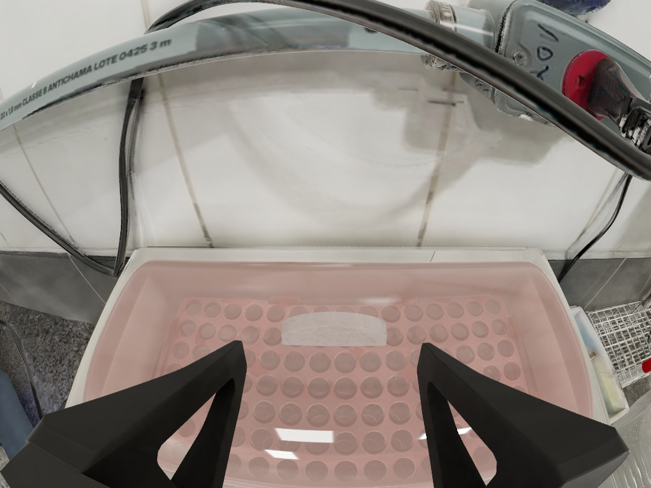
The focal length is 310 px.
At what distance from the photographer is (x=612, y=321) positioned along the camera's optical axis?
30.7cm

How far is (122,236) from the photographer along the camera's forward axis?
184mm

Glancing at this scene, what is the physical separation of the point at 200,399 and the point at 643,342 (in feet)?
1.887

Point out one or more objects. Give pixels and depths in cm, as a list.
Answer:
- thick dark cable (393, 25): 5.0 cm
- white water bath (70, 396): 12.5 cm
- white wire rack (622, 354): 22.7 cm
- thin black cable (568, 267): 21.9 cm

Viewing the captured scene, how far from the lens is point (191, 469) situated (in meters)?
0.070

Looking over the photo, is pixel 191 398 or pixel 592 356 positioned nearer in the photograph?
pixel 191 398

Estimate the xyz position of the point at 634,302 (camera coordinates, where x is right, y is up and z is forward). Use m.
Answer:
(0.449, -0.085, 0.274)

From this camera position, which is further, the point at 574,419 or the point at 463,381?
the point at 463,381

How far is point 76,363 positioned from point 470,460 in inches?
18.11

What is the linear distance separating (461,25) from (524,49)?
1.01 inches

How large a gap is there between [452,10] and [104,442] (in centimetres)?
16.0

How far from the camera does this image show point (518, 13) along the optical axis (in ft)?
0.230

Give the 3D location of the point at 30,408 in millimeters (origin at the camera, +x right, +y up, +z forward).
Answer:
(-411, -230, 236)

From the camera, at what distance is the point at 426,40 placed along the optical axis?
49 mm

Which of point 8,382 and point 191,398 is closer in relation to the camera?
point 191,398

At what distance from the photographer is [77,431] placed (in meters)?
0.034

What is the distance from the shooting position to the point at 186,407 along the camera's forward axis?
0.062 meters

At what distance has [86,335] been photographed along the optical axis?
0.331m
